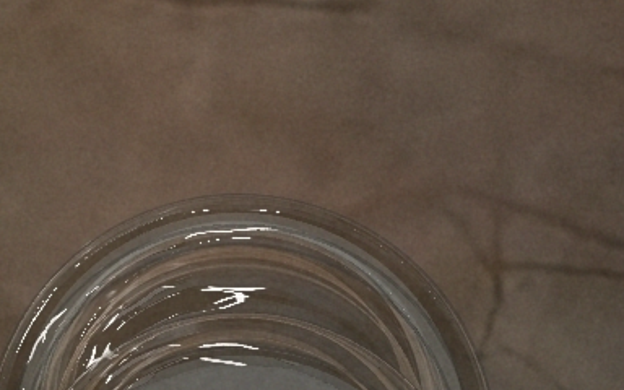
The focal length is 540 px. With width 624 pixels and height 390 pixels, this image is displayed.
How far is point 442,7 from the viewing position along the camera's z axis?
0.136 metres

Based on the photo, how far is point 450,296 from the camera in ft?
0.458

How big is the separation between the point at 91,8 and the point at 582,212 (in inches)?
5.04

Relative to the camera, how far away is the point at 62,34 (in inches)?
4.88

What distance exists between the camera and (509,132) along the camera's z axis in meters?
0.139

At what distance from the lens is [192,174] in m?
0.130

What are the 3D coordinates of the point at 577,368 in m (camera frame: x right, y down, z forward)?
(0.062, 0.041, 0.144)

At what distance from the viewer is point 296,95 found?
132 millimetres

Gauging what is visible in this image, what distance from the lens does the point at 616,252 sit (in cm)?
14.4

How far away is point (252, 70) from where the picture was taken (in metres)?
0.131

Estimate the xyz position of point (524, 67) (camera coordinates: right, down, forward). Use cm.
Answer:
(4.9, -3.1, 13.9)

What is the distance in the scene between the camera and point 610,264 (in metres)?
0.144

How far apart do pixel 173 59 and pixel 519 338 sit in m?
0.108

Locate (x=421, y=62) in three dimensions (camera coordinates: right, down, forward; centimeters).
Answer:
(2.5, -3.2, 13.6)
